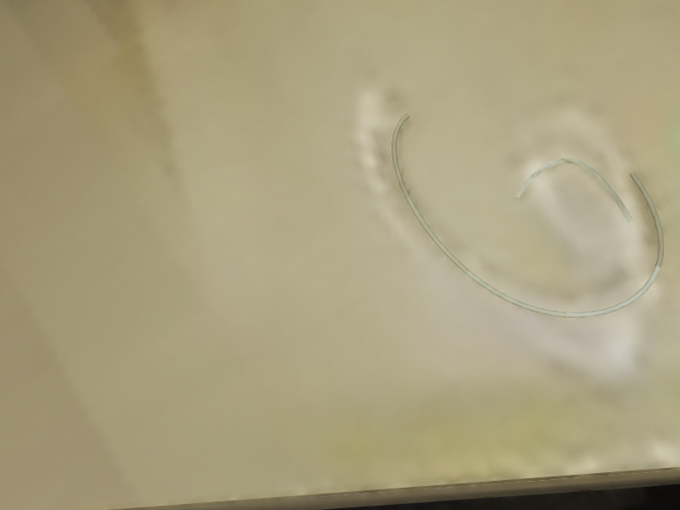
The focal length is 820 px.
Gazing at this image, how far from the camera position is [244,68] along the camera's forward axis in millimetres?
359

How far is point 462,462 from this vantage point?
0.962 ft

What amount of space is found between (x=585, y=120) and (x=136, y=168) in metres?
0.187

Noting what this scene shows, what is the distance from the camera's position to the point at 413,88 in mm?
341

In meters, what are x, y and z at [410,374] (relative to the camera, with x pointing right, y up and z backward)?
(0.026, -0.045, -0.306)

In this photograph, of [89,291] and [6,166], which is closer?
[89,291]

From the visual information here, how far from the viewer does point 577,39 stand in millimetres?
333

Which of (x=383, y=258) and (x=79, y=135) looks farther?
(x=79, y=135)

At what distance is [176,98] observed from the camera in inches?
14.21

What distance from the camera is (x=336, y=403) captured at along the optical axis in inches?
12.12

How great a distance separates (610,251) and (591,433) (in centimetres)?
6.7

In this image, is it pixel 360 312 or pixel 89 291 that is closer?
pixel 360 312

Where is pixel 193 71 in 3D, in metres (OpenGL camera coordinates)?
(-0.065, 0.082, -0.363)

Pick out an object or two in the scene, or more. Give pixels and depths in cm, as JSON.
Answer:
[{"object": "thin curved strand", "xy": [645, 195], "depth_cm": 30.6}]

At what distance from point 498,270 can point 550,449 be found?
67 millimetres

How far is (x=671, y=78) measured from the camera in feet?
1.052

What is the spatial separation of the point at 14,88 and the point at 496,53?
222mm

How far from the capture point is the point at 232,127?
1.153 feet
